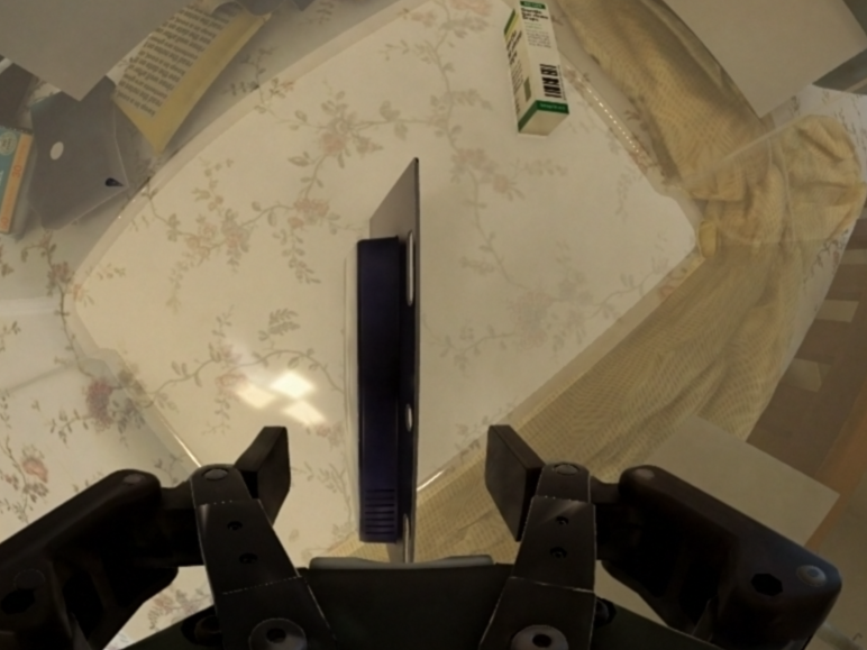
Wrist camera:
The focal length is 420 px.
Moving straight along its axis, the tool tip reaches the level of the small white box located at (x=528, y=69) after 4 in.
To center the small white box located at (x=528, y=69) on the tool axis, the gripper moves 4 in right and 8 in up.
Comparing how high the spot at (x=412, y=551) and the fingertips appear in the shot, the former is lower.
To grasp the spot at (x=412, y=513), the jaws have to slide right.
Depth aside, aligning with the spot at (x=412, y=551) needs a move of 0 in right and 2 in down.
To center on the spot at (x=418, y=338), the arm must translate right.
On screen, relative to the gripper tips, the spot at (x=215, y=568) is lower.
